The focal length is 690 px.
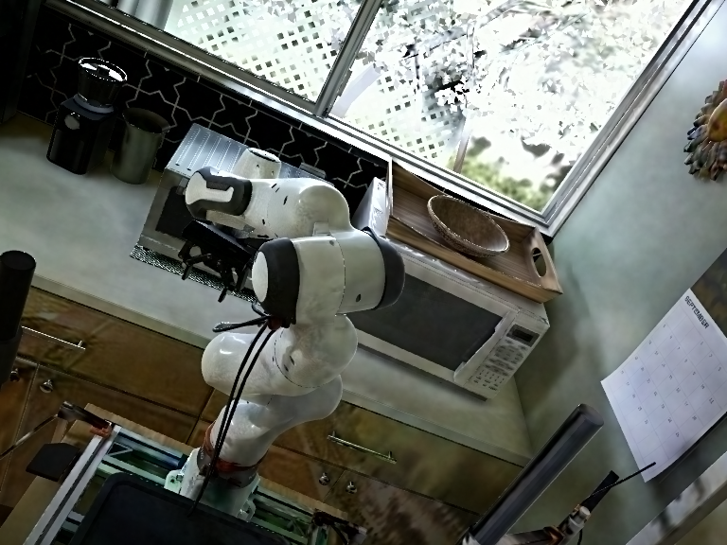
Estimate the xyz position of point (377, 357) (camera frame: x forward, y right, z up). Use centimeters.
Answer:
(184.1, 3.6, -22.5)

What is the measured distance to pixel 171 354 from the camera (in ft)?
5.33

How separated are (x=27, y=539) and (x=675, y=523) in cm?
113.8

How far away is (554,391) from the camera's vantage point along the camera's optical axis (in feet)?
6.04

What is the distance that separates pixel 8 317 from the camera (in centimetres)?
79.1

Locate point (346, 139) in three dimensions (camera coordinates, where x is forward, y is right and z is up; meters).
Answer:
(2.042, -0.049, 0.392)

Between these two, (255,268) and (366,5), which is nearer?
(255,268)

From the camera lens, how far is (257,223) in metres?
1.10

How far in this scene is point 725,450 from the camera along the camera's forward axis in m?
1.24

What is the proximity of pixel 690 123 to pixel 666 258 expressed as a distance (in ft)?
1.25

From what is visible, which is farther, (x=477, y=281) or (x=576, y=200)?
(x=576, y=200)

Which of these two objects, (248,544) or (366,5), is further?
(366,5)

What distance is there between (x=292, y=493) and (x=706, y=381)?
2.939ft

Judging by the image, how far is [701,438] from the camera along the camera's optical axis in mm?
1298

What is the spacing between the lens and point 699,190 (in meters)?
1.60

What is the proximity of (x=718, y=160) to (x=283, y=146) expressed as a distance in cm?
114.3

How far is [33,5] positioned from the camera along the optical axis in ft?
5.80
